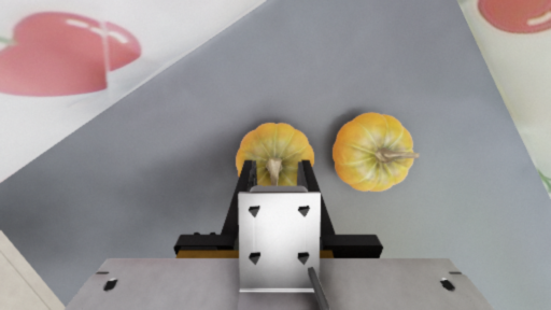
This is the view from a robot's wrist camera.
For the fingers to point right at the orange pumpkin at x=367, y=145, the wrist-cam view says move up.
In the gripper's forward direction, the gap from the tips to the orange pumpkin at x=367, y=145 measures 0.027 m.
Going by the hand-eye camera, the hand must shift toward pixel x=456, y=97 up.
